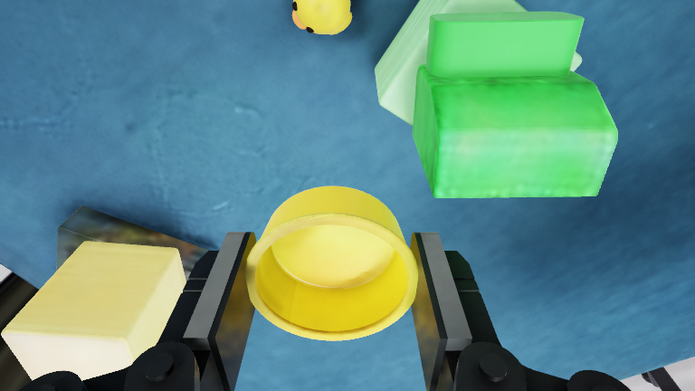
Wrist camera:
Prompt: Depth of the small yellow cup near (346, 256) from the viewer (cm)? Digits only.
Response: 12.1

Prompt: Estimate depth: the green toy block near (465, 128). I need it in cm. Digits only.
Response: 13.7

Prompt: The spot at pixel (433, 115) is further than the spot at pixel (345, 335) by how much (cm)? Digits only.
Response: 3.0

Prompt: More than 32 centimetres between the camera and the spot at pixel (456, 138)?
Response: no

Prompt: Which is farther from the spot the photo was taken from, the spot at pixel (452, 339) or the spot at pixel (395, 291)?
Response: spot at pixel (395, 291)

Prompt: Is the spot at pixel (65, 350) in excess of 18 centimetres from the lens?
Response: yes

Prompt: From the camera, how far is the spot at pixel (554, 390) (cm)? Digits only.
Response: 7.4

